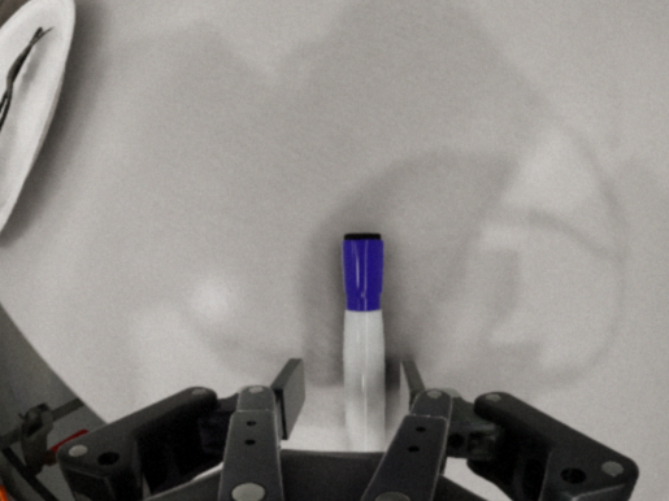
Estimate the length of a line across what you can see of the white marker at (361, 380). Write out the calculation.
Physical size ≈ 1.8 cm
Edges: (344, 380), (384, 380)
Apparent size = 384 - 344 = 40 px
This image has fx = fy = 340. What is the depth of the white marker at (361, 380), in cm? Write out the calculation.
Depth = focal length * physical size / apparent size = 340 * 1.8 / 40 = 15.3 cm
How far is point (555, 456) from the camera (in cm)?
6.2
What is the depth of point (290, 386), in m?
0.12
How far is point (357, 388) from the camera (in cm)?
14.2
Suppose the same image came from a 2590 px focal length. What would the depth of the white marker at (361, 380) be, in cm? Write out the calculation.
Depth = focal length * physical size / apparent size = 2590 * 1.8 / 40 = 116.5 cm
